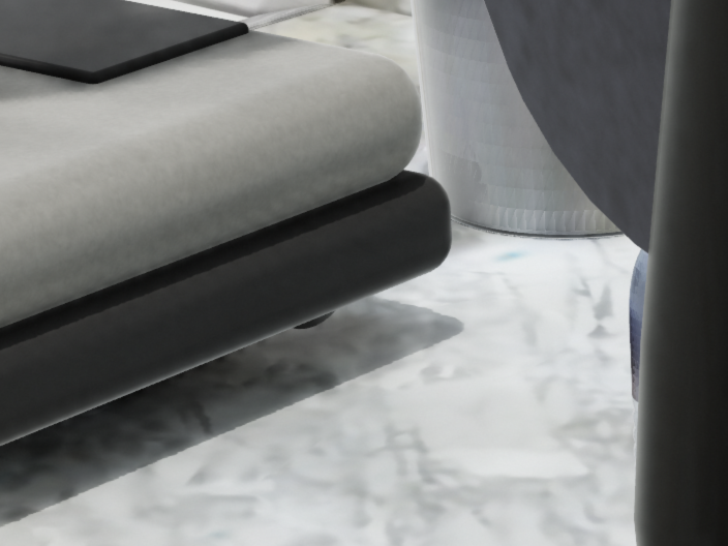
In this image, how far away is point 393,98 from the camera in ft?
10.21

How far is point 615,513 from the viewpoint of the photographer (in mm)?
2863

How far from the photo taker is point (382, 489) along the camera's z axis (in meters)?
2.92

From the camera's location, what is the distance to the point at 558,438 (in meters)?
2.99

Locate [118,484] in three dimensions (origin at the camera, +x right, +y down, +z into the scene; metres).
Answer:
(-0.153, 0.131, 2.955)

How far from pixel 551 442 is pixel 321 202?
0.23 metres

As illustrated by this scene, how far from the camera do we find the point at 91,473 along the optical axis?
2.98 m

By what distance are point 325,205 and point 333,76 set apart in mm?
85

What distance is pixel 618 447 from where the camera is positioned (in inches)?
116.97

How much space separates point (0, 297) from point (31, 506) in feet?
0.47

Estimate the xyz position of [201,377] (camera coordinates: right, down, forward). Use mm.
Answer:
(-107, 69, 3136)

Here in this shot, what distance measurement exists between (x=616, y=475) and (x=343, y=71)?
355mm

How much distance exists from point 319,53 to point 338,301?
0.557 ft

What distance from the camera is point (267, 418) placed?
305.5 centimetres

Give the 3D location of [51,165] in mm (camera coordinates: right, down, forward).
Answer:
(-192, -66, 2928)

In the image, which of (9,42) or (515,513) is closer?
(515,513)

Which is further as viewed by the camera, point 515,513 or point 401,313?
point 401,313

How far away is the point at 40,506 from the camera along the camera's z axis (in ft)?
9.60

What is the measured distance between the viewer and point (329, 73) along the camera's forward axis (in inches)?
121.91

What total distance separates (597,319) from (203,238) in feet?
1.10
